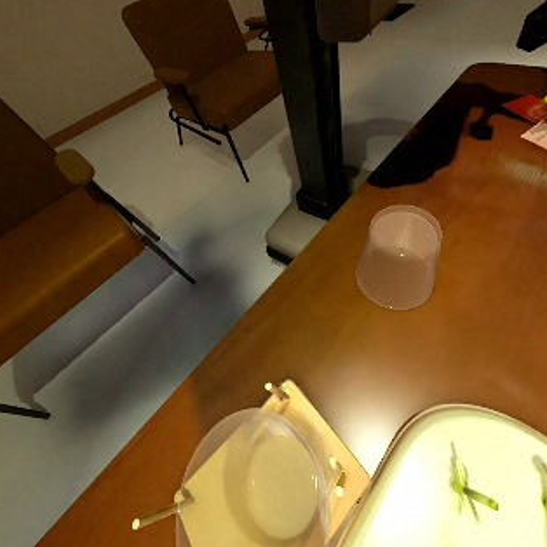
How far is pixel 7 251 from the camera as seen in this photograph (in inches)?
36.99

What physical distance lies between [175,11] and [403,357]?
1744 millimetres

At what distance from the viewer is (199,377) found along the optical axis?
1.186 feet

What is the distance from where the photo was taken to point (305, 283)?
1.244 ft

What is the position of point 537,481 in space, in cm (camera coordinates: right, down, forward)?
(20.7, 15.2, 23.1)

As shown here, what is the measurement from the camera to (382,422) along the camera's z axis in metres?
0.293

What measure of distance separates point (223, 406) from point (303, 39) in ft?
2.078

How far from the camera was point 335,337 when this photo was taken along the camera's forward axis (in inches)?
13.33

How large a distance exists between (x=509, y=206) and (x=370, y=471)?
37.6cm

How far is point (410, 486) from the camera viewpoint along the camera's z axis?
0.823 ft

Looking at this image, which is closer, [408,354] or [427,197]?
[408,354]

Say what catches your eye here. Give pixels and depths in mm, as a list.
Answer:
- clear cup (246, 532): 247 mm

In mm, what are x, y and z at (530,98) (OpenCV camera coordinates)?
(490, -338, 421)

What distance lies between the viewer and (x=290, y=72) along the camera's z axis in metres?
0.522

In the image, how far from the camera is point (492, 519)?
23.1 cm

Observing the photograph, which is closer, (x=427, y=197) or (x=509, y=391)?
(x=509, y=391)

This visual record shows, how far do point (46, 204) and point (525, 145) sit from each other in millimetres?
1454

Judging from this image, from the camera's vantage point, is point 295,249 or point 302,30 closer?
point 302,30
